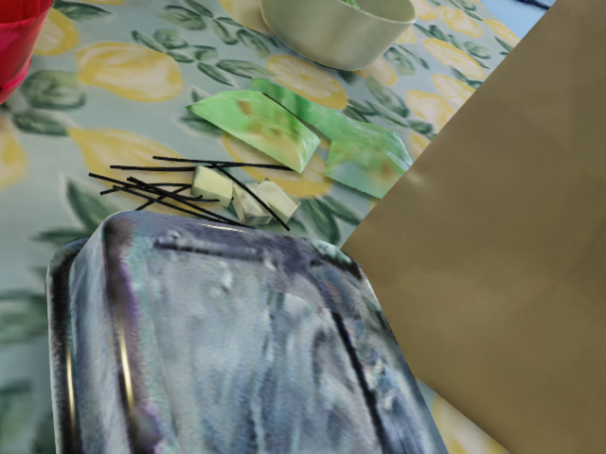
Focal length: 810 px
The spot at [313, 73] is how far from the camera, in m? 0.687 m
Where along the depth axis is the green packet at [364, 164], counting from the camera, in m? 0.577 m
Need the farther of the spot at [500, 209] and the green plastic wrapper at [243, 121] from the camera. the green plastic wrapper at [243, 121]
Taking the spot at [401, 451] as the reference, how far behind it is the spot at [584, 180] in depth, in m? 0.064 m
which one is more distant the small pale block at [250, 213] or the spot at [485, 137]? the small pale block at [250, 213]
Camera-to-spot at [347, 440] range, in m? 0.297 m
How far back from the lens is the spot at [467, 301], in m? 0.421 m
